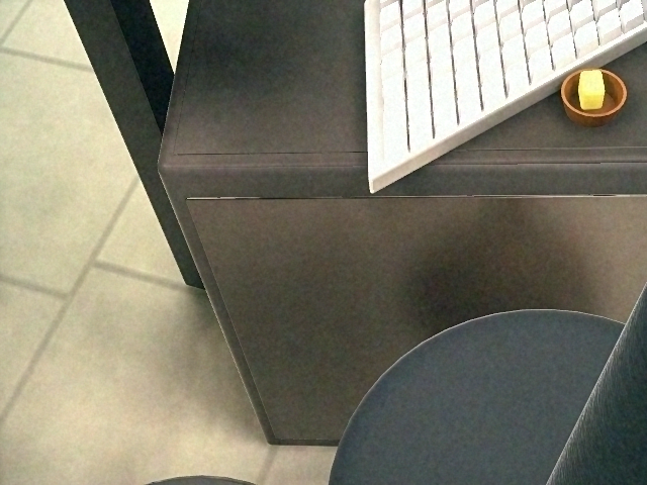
Which is nearer in depth, point (105, 347) or the yellow block at (588, 96)?

the yellow block at (588, 96)

Work out whether point (263, 453) or point (489, 286) is the more distant one.

point (263, 453)

Range to point (509, 290)?

802 mm

I'm trying to tell which is farther from the camera, point (543, 359) or point (469, 267).

point (469, 267)

Is distance camera to point (336, 166) smaller than 1300 mm? (yes/no)

yes

